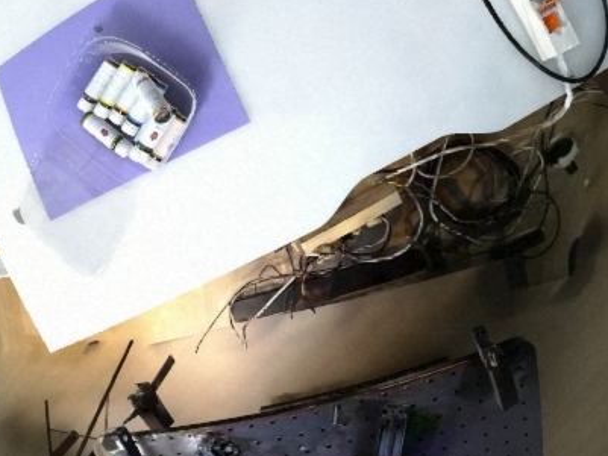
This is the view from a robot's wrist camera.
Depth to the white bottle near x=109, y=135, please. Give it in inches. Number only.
20.7
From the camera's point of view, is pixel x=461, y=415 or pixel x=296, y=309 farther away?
pixel x=296, y=309
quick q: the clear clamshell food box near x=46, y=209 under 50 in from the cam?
yes
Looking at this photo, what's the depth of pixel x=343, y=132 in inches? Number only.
21.4
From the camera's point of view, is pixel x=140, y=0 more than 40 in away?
no
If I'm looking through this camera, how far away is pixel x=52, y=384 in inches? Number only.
57.8
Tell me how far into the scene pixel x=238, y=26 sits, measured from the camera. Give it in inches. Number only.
20.6
